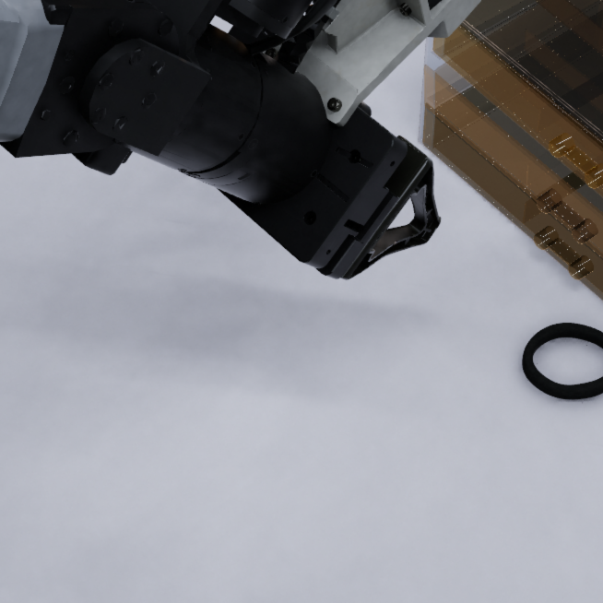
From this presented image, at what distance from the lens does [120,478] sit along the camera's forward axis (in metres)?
0.948

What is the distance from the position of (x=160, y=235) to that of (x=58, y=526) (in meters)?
0.186

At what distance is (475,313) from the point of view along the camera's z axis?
1014mm

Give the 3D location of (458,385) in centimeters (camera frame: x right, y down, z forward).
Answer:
(7.8, 4.2, 98.5)

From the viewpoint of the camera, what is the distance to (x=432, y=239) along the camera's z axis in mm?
1045

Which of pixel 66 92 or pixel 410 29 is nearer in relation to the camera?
pixel 66 92

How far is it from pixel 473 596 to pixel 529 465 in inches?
3.12

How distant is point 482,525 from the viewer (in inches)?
36.75

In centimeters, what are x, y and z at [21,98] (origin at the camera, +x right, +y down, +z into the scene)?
(-9.2, -6.7, 65.0)

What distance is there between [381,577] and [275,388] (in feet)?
0.392

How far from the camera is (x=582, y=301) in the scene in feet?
3.345

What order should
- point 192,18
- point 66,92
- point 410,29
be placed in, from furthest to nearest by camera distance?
1. point 410,29
2. point 192,18
3. point 66,92

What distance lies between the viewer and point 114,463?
3.130 ft

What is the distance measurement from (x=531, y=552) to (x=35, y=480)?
238 mm

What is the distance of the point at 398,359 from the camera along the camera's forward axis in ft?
3.265

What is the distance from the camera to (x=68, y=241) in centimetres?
104.3

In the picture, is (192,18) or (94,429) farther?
(94,429)
